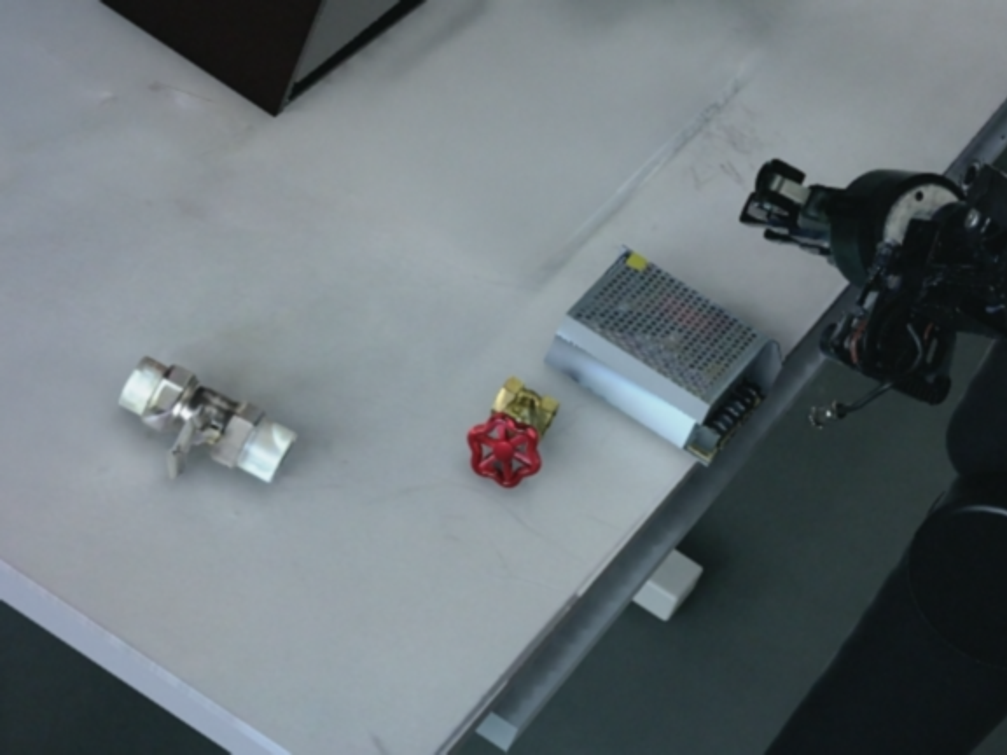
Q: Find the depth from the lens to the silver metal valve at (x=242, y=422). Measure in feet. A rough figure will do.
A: Somewhere near 7 feet.
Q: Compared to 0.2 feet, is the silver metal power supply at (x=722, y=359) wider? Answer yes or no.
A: Yes.
